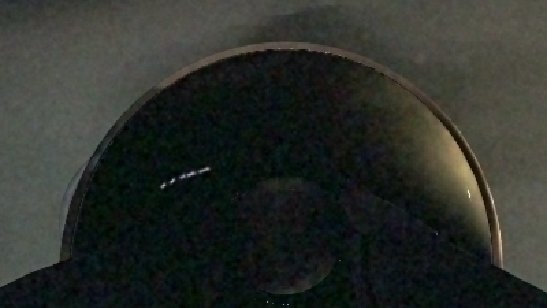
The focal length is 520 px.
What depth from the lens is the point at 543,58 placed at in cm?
25.2

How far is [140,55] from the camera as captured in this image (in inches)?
10.25

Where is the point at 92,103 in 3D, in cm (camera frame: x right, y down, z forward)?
(-8.5, -2.5, 25.4)

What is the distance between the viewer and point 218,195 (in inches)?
5.60

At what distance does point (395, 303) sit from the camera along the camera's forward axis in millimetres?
75

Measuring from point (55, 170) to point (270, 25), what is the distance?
121 mm

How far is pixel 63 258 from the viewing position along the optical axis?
0.487ft

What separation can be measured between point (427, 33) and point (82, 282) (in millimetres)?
222

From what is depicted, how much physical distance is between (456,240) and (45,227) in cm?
17.8

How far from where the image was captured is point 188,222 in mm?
111

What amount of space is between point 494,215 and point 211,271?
83mm

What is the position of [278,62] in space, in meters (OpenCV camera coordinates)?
(0.002, -0.028, 0.154)

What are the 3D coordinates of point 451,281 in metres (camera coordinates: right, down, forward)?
(0.025, 0.018, 0.073)

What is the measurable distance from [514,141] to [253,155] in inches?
6.08

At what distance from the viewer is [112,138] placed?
0.513 feet

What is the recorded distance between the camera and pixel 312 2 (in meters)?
0.265

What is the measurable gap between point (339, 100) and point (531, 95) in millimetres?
147

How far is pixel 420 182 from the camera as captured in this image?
14.1cm
